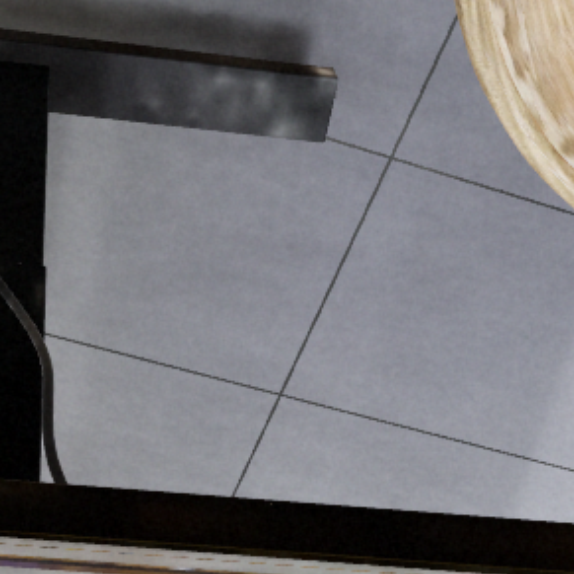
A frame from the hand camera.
Prompt: Is the surface at (413, 543) nearer the camera than the surface at (99, 139), or is it the reverse?
(A) the surface at (413, 543)
(B) the surface at (99, 139)
Response: A

Prompt: Give the depth of the surface at (395, 415) relative to the camera.
(A) 1.54 meters
(B) 2.66 meters
Response: A

Prompt: Please report the distance between the lens and the surface at (103, 279).
(A) 0.50 meters
(B) 1.41 meters
(C) 0.84 meters
Response: B

